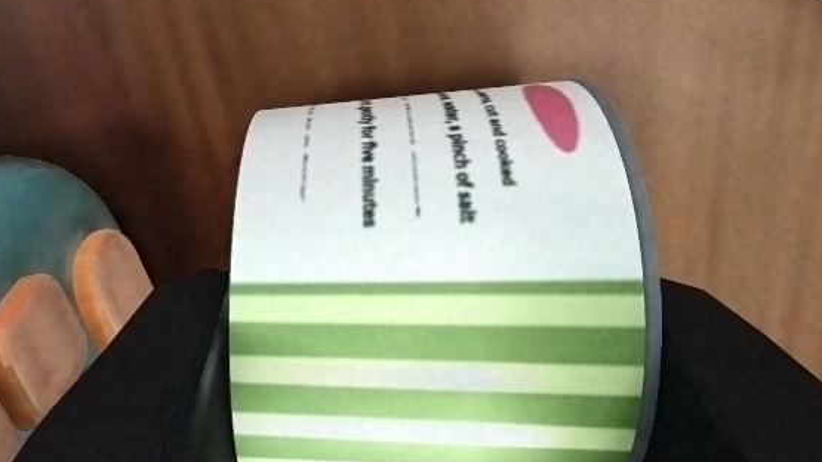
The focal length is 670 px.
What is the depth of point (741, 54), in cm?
12.9
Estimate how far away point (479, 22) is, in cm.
12.6
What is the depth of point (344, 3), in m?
0.124
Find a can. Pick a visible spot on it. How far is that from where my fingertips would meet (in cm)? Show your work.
Where the fingertips would meet: pixel (423, 334), depth ~ 10.0 cm
Can: pixel (400, 308), depth ~ 8.1 cm
Forward = object depth - fingertip depth = 8.1 - 10.0 = -1.9 cm
Right of the fingertips ~ -0.4 cm
Down from the fingertips ~ -0.8 cm
Distance = sqrt(forward**2 + right**2 + down**2) = sqrt((-1.9)**2 + (-0.4)**2 + (-0.8)**2) = 2.1 cm
